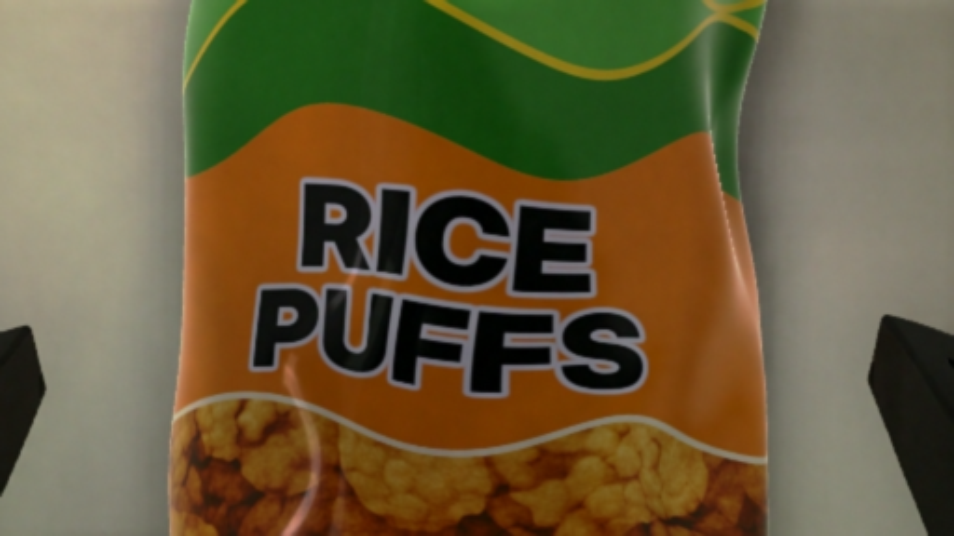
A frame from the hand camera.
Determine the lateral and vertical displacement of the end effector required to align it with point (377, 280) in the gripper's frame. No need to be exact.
1 cm to the left; 0 cm up
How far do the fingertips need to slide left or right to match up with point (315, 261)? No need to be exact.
2 cm to the left
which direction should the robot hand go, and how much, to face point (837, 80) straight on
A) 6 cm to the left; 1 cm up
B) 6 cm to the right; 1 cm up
B
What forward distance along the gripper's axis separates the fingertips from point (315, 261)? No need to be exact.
2 cm
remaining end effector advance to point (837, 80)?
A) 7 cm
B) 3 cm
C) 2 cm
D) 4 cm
A
